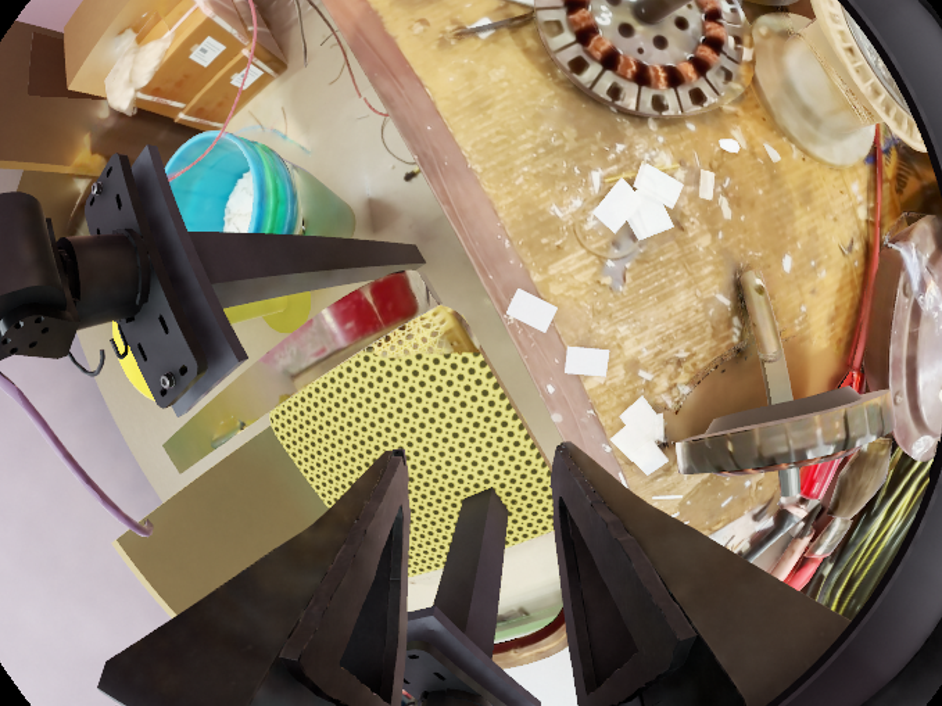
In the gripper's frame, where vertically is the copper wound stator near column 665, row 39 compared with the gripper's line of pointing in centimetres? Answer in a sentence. In the gripper's frame, the copper wound stator sits relative to its pointing line, up or down, at 14.9 centimeters up.
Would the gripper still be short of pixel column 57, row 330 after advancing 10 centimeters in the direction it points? no
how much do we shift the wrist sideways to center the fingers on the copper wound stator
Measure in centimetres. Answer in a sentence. To line the gripper up with the copper wound stator, it needs to move 10.8 centimeters right.
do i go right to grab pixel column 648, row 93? yes
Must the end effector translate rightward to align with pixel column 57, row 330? no
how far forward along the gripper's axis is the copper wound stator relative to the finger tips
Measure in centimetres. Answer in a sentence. The along-axis distance from the fingertips to the copper wound stator works out to 14.6 centimeters.
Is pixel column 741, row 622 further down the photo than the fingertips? Yes.
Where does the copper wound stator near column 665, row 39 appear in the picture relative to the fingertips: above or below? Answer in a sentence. In the picture, the copper wound stator near column 665, row 39 is above the fingertips.
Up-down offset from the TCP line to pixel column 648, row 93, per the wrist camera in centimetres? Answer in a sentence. According to the wrist camera, pixel column 648, row 93 sits relative to the claw's center line at 11.3 centimeters up.
